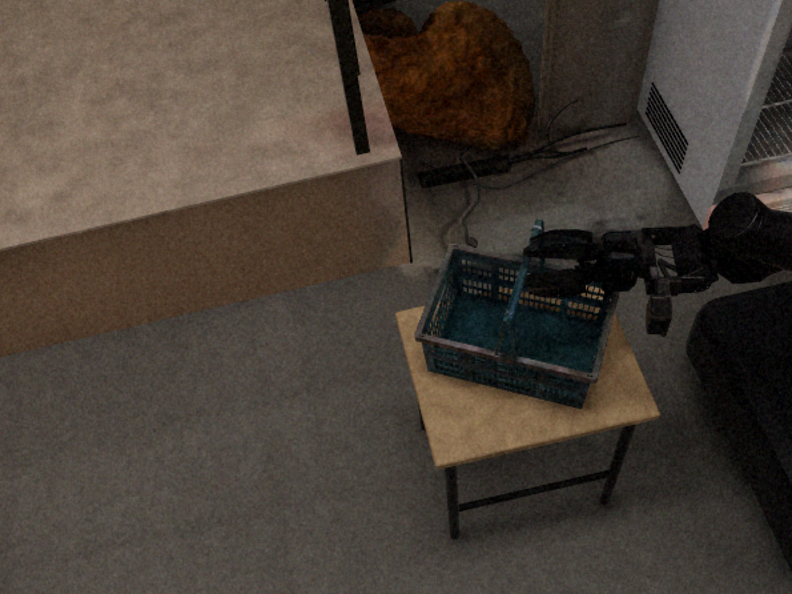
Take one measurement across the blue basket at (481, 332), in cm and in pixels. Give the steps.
Physical size ≈ 29.6 cm
Opposite edges: (427, 300), (606, 345)
Size in the image = √((606 - 427)² + (345 - 300)²) = 185 px
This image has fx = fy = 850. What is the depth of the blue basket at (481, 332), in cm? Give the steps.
Depth = focal length × physical size / size in the image = 850 × 29.6 / 185 = 136.0 cm
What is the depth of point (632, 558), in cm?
169.1
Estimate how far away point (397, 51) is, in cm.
226.2
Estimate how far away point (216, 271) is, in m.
2.02
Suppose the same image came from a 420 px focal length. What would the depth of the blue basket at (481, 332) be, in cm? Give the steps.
Depth = focal length × physical size / size in the image = 420 × 29.6 / 185 = 67.2 cm
